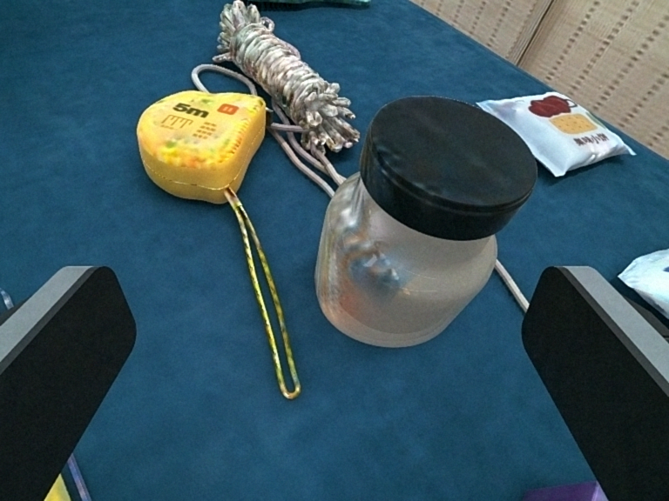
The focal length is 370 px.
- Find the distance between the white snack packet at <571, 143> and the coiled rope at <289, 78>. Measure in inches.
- around 8.6 inches
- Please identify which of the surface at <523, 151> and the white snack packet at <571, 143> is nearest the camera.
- the surface at <523, 151>
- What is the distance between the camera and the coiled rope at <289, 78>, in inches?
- around 10.2 inches
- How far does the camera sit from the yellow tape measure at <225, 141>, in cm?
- around 20.9 centimeters
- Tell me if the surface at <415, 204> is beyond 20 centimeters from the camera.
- no
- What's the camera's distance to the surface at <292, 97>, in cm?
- around 25.8 centimeters
